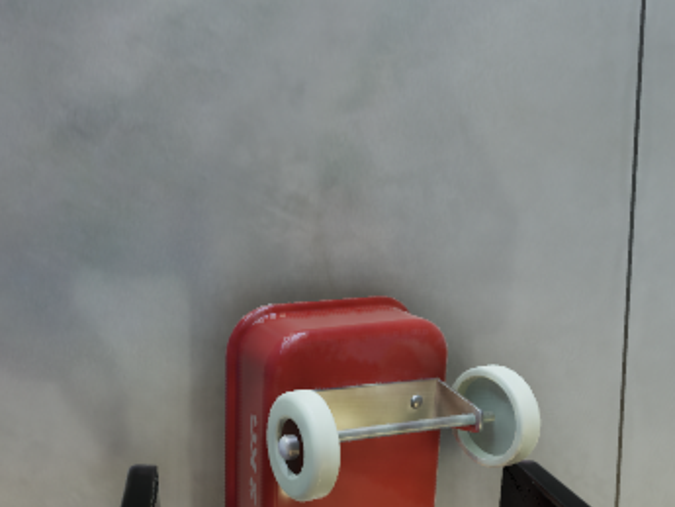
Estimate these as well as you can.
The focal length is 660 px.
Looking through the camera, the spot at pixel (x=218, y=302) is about 16.2 centimetres away.
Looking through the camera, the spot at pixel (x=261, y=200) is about 16.2 centimetres away.
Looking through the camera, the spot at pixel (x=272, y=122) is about 16.1 centimetres away.
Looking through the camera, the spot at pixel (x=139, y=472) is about 13.5 centimetres away.
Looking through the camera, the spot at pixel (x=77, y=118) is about 15.1 centimetres away.
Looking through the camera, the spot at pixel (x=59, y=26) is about 14.8 centimetres away.
